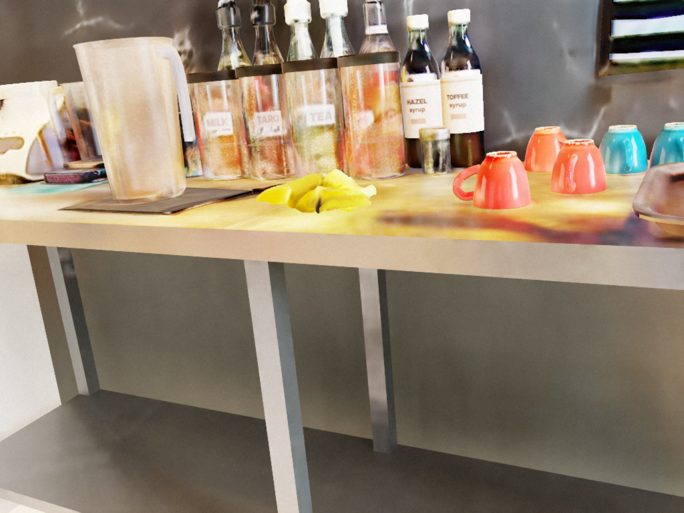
From the camera, how far is the clear plastic pitcher at (135, 168)?
Answer:
88.7 cm
Which sits in front relative to the camera, the yellow cloth at (321, 197) or the jar at (310, 105)?
Answer:
The yellow cloth
Distance of the small shaker at (431, 149) relative to the blue cup at (629, 153)?
Answer:
27.0 cm
The blue cup at (629, 153) or the small shaker at (431, 149): which one is nearer the camera?
Answer:
The blue cup
Based on this photo, what's the distance between the clear plastic pitcher at (135, 168) and the point at (476, 127)?
Answer:
50.8 cm
Which one's further back, the point at (112, 408) or the point at (274, 503)?
Answer:
The point at (112, 408)
Is the camera more than 60 cm away from the point at (310, 453)?
Answer:
Yes
